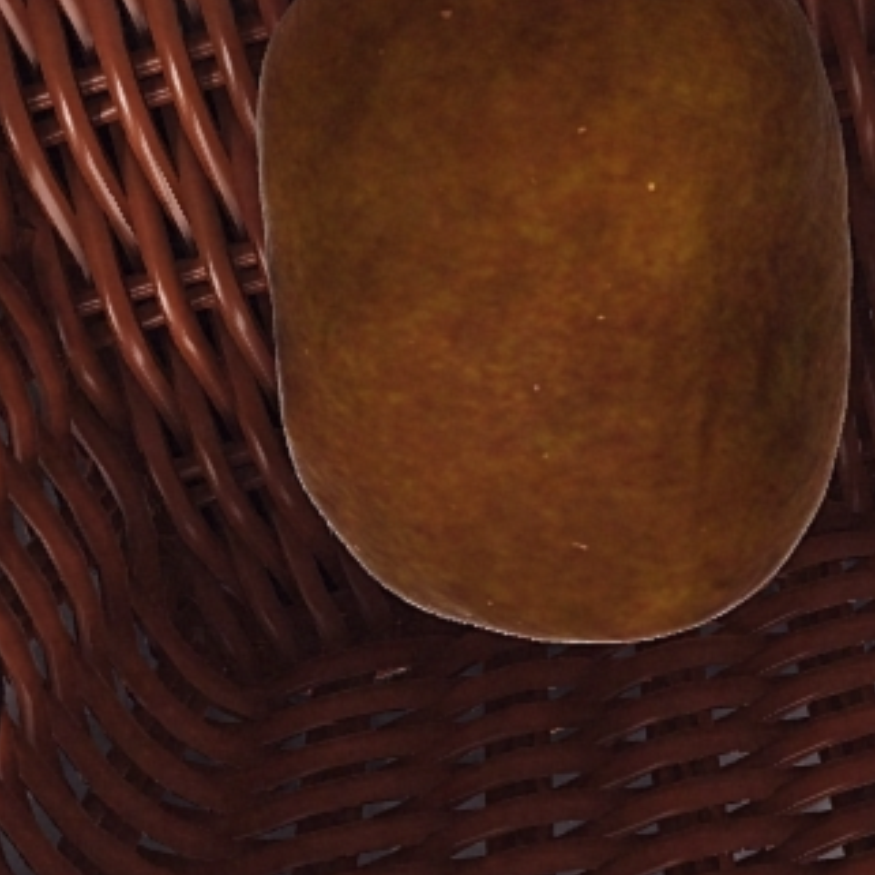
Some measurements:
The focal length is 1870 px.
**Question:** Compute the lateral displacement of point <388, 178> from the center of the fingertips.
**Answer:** Left: 0.012m

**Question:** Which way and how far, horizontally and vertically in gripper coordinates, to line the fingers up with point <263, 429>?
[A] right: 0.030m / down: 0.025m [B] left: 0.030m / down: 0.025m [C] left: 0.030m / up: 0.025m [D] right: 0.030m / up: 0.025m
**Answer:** B

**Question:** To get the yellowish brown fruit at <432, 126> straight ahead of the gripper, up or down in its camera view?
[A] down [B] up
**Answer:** B

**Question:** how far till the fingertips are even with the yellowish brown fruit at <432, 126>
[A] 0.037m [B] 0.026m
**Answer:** A

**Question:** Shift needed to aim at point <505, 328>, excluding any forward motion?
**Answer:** Left: 0.003m / up: 0.007m

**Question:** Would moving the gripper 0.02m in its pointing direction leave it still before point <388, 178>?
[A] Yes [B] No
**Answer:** A

